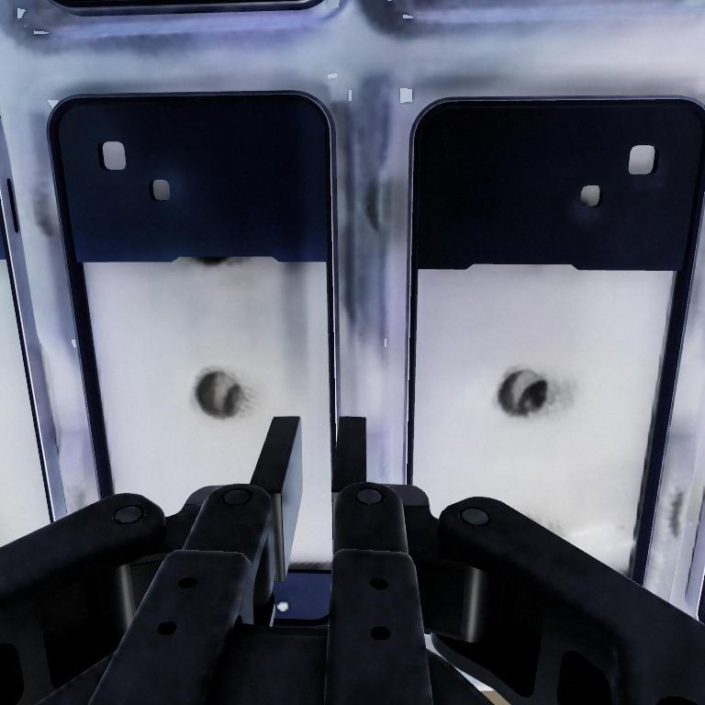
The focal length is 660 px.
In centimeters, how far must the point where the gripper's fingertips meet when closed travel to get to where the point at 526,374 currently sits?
6.9

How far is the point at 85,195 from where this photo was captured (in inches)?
7.03

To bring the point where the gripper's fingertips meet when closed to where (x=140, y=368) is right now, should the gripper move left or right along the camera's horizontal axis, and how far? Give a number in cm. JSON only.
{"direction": "left", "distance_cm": 5.6}

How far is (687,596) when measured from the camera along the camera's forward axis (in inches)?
8.40

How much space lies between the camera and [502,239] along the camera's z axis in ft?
0.577

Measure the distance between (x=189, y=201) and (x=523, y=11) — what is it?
3.84 inches

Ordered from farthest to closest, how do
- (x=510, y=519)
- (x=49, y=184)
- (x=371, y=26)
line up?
(x=49, y=184) > (x=371, y=26) > (x=510, y=519)

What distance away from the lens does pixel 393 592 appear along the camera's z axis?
0.286 feet

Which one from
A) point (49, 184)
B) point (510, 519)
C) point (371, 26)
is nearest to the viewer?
point (510, 519)

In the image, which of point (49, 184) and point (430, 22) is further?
point (49, 184)

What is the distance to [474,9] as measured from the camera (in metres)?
0.164

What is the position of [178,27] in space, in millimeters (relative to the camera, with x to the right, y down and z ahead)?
(-44, -82, 167)

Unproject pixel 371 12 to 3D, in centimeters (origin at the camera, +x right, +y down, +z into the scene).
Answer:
(0.5, -8.2, 15.8)

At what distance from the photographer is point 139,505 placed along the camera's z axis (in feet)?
0.377

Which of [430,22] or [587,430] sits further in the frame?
[587,430]

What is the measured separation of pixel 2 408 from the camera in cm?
20.5

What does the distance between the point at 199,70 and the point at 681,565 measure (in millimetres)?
205

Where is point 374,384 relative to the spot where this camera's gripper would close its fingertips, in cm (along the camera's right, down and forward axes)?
(1.4, -1.6, 2.8)

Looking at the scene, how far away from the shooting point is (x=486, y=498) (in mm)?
118

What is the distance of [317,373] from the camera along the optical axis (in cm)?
19.6

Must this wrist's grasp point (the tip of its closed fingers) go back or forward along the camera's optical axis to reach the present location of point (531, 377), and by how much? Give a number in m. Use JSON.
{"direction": "forward", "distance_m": 0.030}

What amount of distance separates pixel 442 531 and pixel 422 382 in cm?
8.7

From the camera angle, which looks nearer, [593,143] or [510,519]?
[510,519]

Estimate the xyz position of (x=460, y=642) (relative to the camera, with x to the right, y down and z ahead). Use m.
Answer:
(0.019, 0.051, 0.116)

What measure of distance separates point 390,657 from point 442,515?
0.128 feet

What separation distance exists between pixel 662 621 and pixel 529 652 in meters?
0.031

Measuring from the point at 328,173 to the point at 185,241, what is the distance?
44mm
